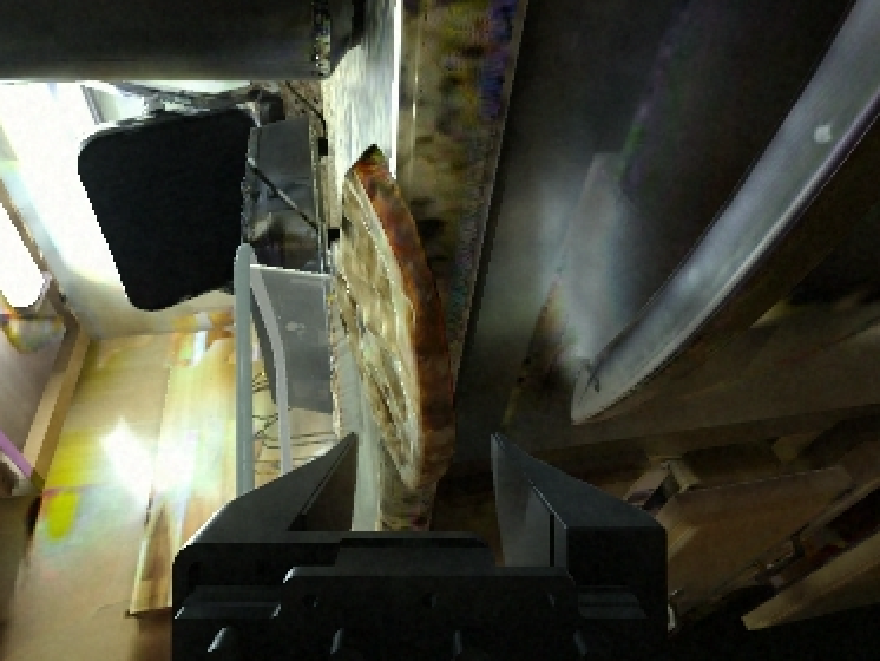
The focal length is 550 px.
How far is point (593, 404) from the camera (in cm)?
26.1
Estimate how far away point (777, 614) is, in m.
0.699
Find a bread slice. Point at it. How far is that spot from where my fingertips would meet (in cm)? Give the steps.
Where the fingertips would meet: at (424, 450), depth ≈ 18.8 cm
Bread slice: at (388, 310), depth ≈ 16.6 cm
Ahead = object depth − fingertip depth = 16.6 − 18.8 = -2.2 cm
Right of the fingertips ≈ -1.1 cm
Down from the fingertips ≈ -4.9 cm
Straight-line distance = √(ahead² + right² + down²) = √((-2.2)² + (-1.1)² + (-4.9)²) = 5.5 cm
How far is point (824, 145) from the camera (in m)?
0.130
